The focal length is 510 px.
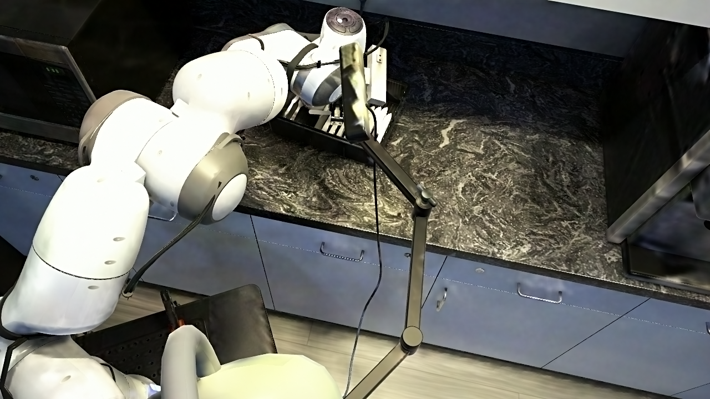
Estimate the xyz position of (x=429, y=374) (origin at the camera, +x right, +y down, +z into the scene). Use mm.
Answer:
(263, 622, 1803)

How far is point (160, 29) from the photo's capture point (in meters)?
1.251

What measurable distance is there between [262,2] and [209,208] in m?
0.981

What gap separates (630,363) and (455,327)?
540mm

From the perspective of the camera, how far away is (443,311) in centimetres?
150.9

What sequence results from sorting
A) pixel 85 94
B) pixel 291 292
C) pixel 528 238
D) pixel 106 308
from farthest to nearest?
pixel 291 292 > pixel 528 238 > pixel 85 94 > pixel 106 308

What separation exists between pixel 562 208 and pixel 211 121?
901 mm

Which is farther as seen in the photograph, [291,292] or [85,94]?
[291,292]

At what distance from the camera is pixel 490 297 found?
1.358 m

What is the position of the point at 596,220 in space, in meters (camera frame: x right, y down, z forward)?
(0.571, 0.049, 1.200)

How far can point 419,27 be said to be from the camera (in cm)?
136.5

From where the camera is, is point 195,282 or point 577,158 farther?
point 195,282

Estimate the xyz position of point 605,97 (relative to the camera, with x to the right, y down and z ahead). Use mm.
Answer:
(668, -273, 1353)

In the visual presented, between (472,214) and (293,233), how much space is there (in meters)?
0.441

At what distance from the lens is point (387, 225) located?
116.5cm

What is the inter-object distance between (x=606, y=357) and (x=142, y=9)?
1611mm

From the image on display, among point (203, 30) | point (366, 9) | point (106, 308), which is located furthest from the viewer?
point (203, 30)

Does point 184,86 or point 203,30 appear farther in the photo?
point 203,30

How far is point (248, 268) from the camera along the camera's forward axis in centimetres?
153.9

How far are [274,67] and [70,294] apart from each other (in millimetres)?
388

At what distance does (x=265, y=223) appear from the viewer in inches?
49.36

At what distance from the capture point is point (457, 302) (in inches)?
56.31

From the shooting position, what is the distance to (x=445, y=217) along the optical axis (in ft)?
3.885
